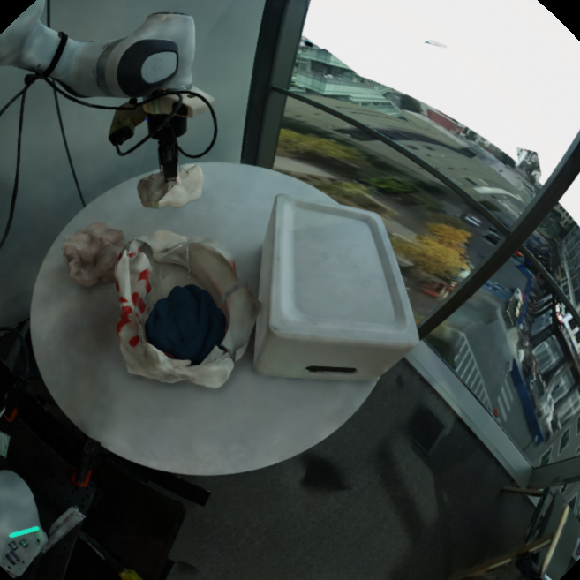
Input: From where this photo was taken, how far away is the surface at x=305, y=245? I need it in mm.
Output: 511 millimeters
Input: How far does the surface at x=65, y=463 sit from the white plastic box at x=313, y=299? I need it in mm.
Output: 554 millimeters
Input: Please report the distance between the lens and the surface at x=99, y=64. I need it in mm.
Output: 198 millimeters
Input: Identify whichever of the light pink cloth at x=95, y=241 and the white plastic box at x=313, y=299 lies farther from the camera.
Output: the light pink cloth
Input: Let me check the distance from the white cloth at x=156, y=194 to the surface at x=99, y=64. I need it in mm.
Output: 299 millimeters
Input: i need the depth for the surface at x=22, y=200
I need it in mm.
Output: 724 millimeters
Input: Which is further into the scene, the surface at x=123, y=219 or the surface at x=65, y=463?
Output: the surface at x=123, y=219
